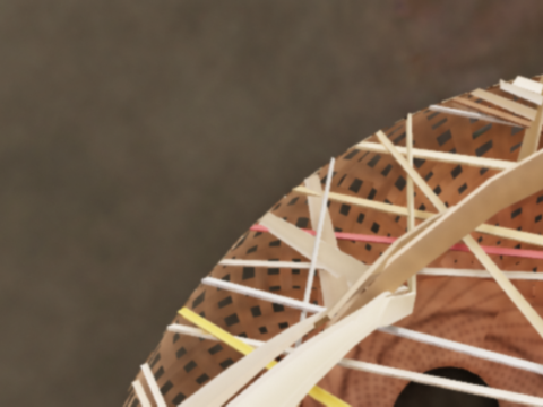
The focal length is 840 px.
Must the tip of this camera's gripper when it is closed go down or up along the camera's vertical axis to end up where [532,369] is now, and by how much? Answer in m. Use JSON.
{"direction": "down", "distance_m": 0.020}

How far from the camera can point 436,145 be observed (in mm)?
226

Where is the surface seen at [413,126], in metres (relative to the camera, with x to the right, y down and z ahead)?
(0.034, -0.019, 0.201)

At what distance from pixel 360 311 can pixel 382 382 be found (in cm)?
16.9

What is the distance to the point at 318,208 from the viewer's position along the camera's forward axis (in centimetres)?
16.8

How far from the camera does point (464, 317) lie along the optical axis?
0.277 metres

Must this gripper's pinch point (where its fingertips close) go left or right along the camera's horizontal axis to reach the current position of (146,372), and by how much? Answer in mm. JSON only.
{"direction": "left", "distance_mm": 30}

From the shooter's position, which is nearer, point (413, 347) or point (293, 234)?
point (293, 234)

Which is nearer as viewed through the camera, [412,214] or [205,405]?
[205,405]

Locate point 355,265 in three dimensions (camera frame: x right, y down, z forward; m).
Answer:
(0.016, 0.012, 0.163)

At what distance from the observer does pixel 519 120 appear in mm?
175

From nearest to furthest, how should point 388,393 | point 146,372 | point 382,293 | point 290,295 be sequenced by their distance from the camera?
point 382,293 → point 146,372 → point 290,295 → point 388,393

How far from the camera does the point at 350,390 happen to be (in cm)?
27.4

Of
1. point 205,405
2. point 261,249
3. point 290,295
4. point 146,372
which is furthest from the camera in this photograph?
point 290,295

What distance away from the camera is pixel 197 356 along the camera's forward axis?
22.8 cm

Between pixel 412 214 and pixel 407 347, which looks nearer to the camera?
pixel 412 214

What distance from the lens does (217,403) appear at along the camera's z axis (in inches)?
2.74

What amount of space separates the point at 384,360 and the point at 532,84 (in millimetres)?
126

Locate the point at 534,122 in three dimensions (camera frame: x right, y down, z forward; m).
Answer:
(0.055, -0.017, 0.175)

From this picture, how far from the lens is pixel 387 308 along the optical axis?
12.0cm

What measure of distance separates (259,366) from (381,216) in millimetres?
171

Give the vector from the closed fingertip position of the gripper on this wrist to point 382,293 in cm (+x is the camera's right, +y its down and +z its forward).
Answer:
(1.0, 0.4, 3.9)

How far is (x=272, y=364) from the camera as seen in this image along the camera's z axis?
15.1 centimetres

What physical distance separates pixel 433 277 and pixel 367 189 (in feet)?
0.171

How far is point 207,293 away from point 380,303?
0.092m

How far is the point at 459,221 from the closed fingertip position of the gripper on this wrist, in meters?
0.050
